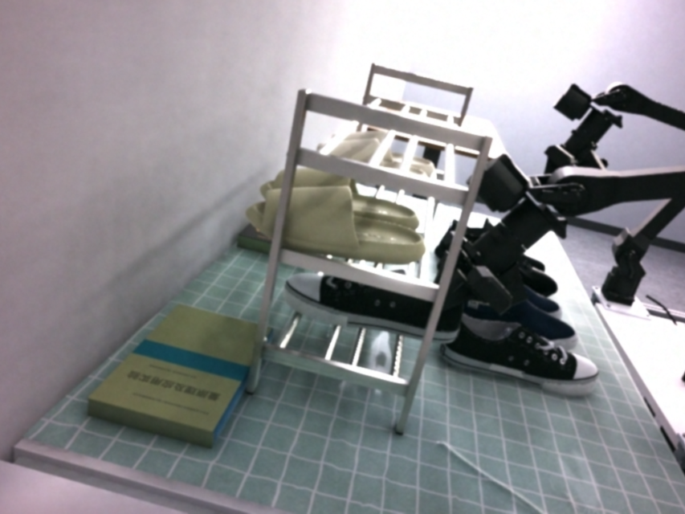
Input: Depth check: which is nearer the camera, the black canvas shoe located at (507, 355) or the spot at pixel (442, 505)? Format: JSON
Output: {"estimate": "spot at pixel (442, 505)"}
Input: distance camera the metal shoe rack located at (265, 352)
[metres] Format: JSON
Output: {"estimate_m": 0.786}
Input: Estimate depth: the spot at pixel (233, 258). [metres] Format: JSON
Output: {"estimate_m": 1.201}
Input: The spot at pixel (475, 174) is it farther from camera than the spot at pixel (316, 379)? Format: JSON
Output: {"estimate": false}
Input: Looking at this photo, is the spot at pixel (446, 311) or the spot at pixel (169, 394) farther from where the picture was taken? Format: JSON
Output: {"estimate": "spot at pixel (446, 311)"}
Input: Say the depth of the spot at pixel (161, 115). [metres] Format: JSON
Output: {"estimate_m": 0.788}
